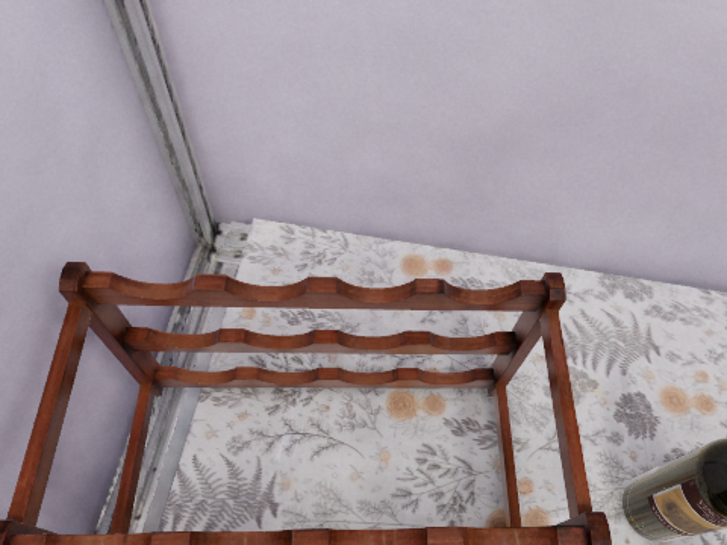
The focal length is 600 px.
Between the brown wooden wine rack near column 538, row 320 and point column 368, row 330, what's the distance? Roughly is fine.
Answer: 29 cm
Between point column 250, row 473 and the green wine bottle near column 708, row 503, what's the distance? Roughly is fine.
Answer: 48 cm
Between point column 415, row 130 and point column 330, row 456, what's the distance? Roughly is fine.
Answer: 39 cm
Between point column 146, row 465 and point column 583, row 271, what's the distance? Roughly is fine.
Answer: 63 cm
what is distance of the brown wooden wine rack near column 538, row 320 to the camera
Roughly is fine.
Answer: 55 cm
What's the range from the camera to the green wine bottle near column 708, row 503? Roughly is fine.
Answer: 53 cm
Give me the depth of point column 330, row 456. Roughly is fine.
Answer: 71 cm
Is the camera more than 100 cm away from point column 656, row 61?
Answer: No
